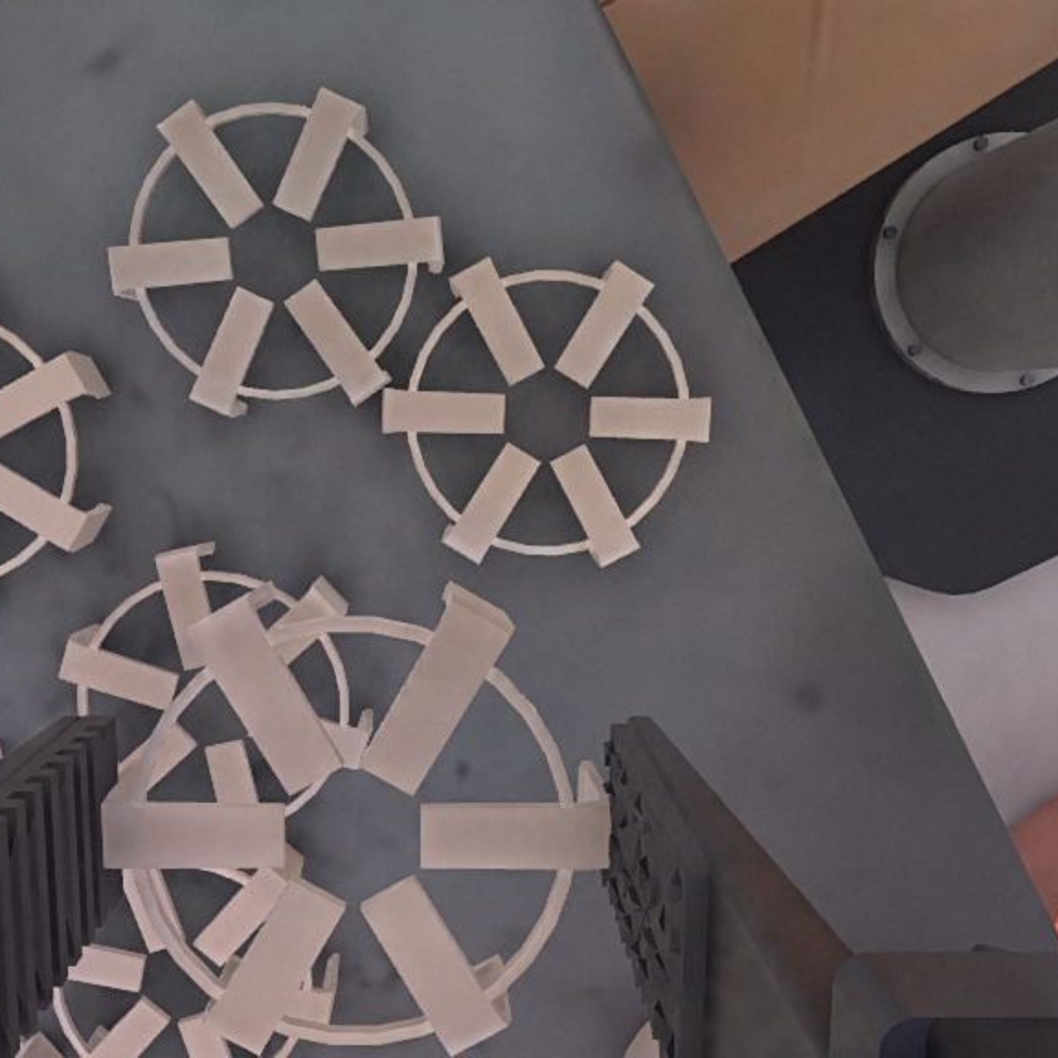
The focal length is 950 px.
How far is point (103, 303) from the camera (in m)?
0.19
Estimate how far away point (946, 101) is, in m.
0.54
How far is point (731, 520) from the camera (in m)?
0.20
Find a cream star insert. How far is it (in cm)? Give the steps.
Pixel: (476, 623)
Opposite edges: (227, 604), (479, 1041)
Size in pixels = sqrt((479 - 227)^2 + (1041 - 604)^2) = 504 px
True size: about 6.3 cm
Distance from the camera = focal length * true size / size in pixels = 950 * 6.3 / 504 = 11.9 cm
